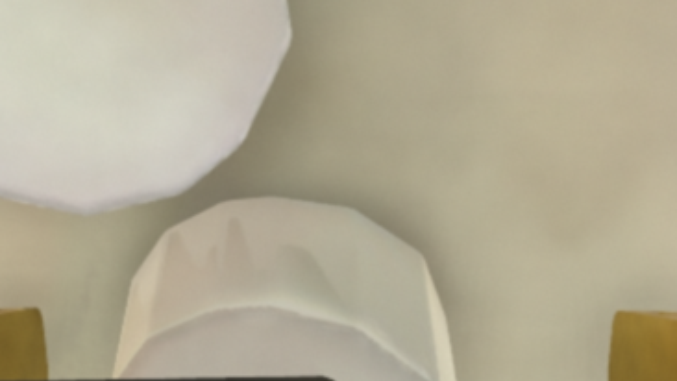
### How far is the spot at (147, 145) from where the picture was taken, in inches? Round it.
5 in

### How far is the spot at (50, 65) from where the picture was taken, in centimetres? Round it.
13 cm

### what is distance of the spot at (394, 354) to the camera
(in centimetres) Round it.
15 cm

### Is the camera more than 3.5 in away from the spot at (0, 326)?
Yes

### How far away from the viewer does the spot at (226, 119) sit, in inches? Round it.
5 in

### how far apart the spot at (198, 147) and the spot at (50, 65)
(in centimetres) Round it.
2 cm

